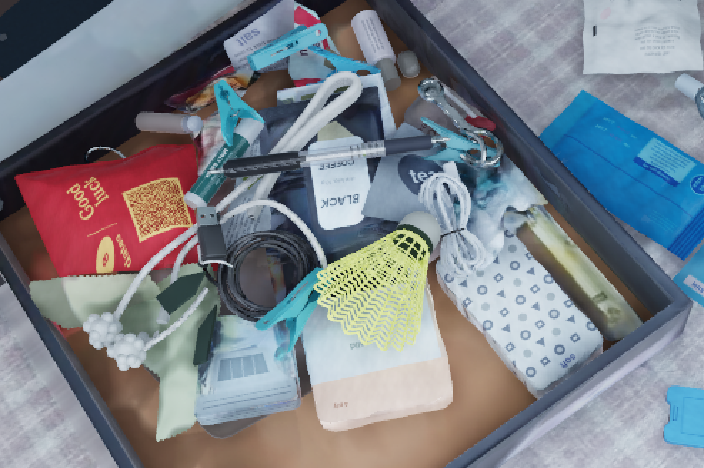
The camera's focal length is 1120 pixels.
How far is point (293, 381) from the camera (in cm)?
65.1
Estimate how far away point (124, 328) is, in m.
0.698
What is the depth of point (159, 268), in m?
0.706
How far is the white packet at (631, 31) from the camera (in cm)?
75.3
